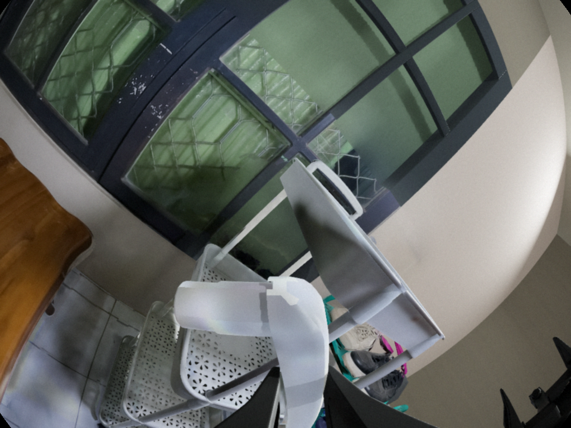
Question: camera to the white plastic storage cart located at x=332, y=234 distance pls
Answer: 23.6 centimeters

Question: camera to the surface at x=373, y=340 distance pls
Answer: 77.3 centimeters

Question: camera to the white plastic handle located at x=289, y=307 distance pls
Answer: 6.1 centimeters

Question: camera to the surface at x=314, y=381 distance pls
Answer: 7.5 centimeters

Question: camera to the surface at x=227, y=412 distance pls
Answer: 72.7 centimeters

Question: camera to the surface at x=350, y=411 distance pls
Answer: 4.9 centimeters

